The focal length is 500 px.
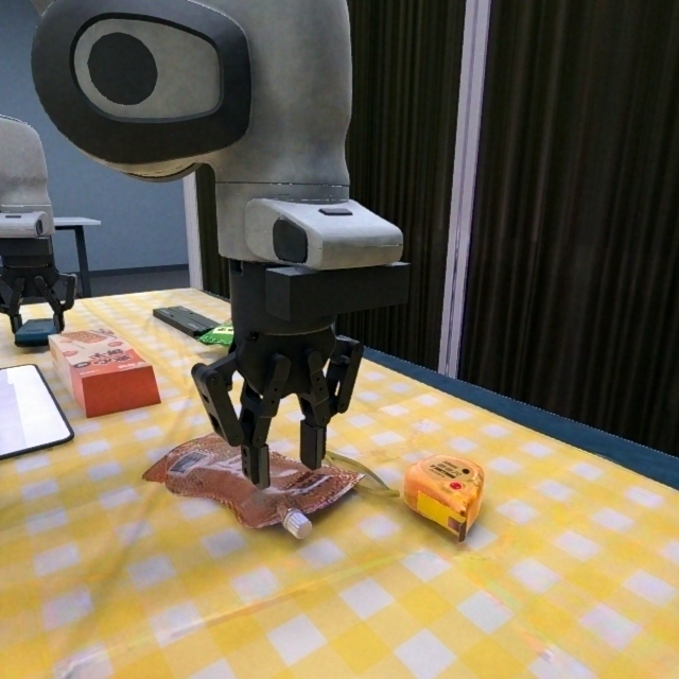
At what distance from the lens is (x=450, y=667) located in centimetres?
28.7

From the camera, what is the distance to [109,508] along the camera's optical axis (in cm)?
42.5

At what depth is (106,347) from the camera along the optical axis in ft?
2.252

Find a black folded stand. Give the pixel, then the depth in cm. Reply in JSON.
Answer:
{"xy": [189, 317], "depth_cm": 100.5}

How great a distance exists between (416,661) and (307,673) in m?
0.063

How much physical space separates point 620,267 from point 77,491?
915mm

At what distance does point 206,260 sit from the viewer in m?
1.736

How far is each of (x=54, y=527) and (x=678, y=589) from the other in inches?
18.38

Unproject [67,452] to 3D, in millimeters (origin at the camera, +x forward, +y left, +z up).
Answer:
(515, 280, -116)

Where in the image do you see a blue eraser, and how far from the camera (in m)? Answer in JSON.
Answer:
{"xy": [27, 334], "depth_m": 0.815}

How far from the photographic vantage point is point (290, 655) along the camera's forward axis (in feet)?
0.963

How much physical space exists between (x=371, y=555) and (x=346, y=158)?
122.7cm

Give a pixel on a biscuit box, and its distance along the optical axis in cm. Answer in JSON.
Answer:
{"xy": [97, 390], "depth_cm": 58.9}

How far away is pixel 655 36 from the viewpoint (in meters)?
0.808

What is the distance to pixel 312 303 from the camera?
27.6cm

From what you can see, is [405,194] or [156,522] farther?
[405,194]

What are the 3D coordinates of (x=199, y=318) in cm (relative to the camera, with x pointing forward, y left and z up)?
(99.8, 27.8, 4.1)

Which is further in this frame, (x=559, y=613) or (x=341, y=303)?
(x=559, y=613)

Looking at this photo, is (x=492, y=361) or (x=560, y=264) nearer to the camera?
(x=560, y=264)

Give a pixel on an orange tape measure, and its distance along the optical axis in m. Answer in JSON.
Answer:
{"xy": [437, 475], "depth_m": 0.418}

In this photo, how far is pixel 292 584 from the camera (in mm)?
348
